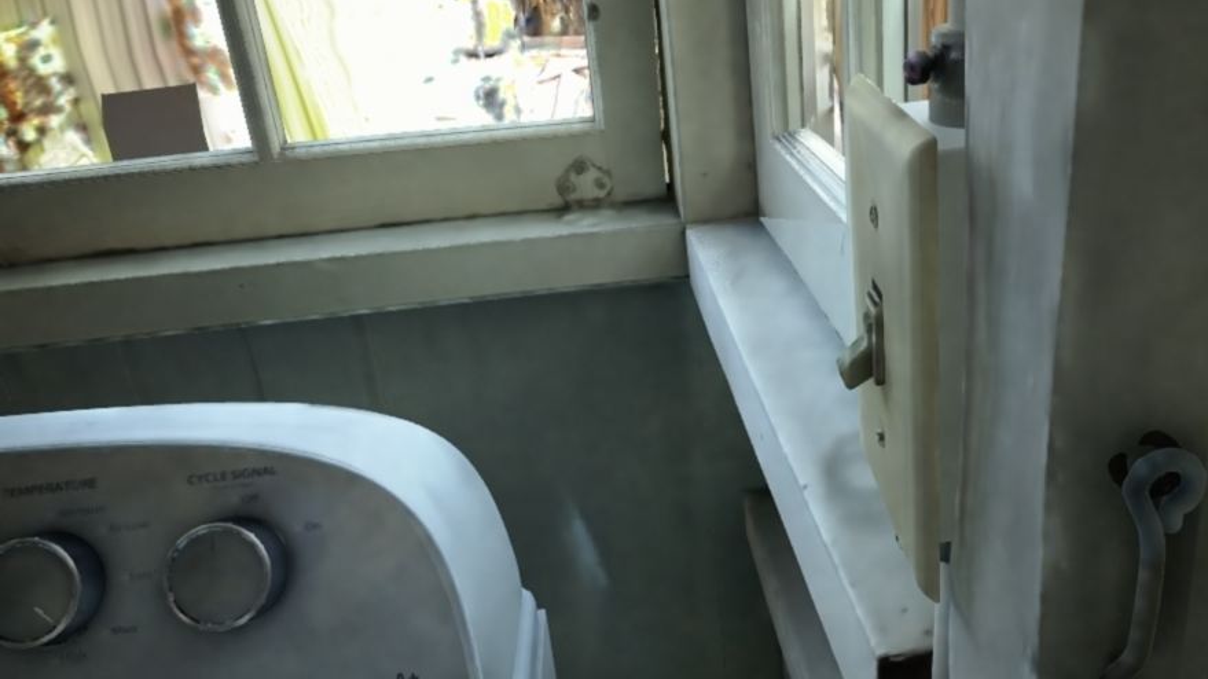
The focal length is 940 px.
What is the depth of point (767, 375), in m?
0.456
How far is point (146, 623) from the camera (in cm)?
45.2
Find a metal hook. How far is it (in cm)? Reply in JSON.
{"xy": [1190, 498], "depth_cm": 15.6}
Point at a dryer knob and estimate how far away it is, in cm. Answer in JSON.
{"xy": [223, 564], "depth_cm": 43.7}
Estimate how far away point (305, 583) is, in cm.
46.0
